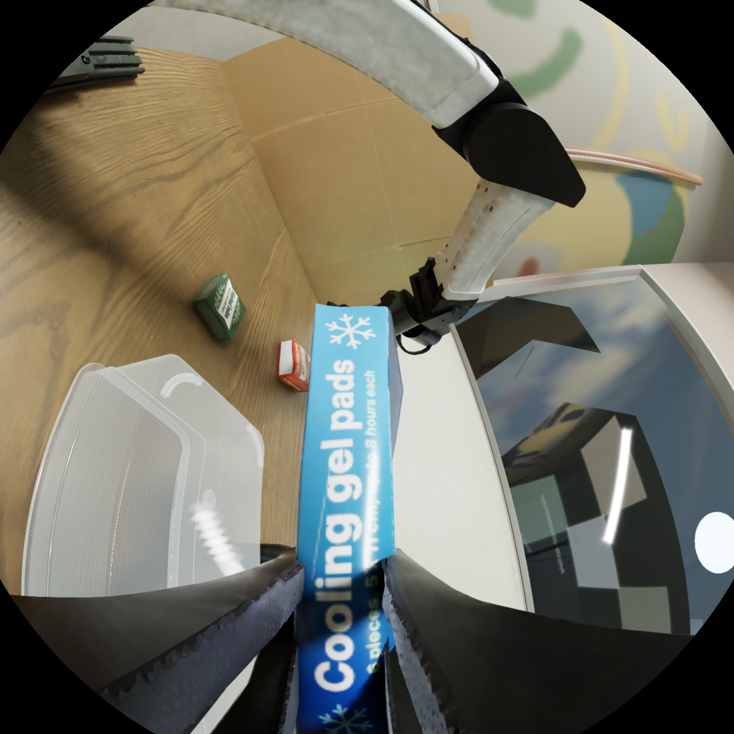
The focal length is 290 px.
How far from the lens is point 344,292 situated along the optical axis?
0.84 m

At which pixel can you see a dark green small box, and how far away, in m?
[218,298], 0.295 m

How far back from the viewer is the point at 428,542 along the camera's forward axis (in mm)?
477

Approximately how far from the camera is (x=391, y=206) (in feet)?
2.12

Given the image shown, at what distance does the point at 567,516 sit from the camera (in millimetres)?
454

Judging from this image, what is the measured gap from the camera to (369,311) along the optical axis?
0.10m

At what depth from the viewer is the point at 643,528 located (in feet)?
1.20

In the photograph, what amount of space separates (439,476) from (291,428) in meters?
0.31

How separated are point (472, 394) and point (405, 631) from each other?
675 mm

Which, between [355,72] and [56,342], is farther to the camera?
[355,72]

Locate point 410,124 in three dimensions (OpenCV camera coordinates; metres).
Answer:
(0.096, -0.532, 0.482)

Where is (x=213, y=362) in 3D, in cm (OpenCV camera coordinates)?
(-18.1, -0.6, 31.0)

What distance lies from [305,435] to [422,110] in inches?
7.11

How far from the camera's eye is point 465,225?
10.25 inches

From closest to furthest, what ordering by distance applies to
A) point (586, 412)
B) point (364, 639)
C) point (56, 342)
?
point (364, 639) < point (56, 342) < point (586, 412)

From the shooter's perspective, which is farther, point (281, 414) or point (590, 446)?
point (590, 446)

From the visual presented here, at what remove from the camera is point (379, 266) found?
78.4 centimetres

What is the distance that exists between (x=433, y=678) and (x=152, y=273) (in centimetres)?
32.0
